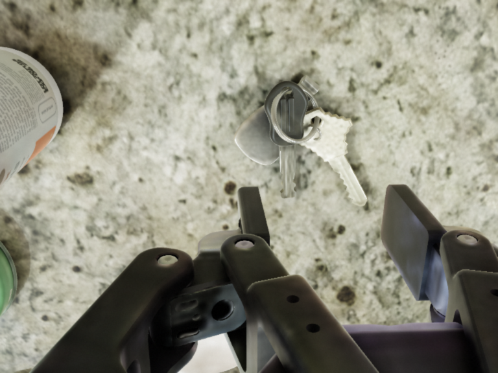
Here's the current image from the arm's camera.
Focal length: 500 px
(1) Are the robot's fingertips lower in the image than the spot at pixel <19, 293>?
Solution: no
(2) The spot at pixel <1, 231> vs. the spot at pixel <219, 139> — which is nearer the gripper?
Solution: spot at pixel <219, 139>
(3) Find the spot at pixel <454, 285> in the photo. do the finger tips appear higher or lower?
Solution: higher
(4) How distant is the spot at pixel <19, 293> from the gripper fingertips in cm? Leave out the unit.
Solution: 18.4
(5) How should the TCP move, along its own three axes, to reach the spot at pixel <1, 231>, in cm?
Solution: 14.6 left, 4.7 down, 7.9 forward
